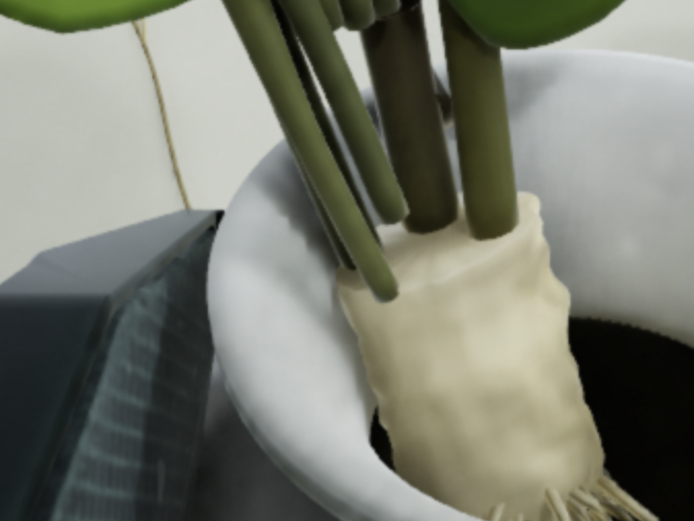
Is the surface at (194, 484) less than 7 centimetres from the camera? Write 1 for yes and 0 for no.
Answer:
0
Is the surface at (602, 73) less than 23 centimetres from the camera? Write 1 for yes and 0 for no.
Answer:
1
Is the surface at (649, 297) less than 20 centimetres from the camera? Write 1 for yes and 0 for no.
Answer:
1
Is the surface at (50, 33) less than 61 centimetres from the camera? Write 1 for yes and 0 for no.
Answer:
1
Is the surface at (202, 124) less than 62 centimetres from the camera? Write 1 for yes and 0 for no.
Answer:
1
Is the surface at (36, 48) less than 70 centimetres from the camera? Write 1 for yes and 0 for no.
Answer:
1
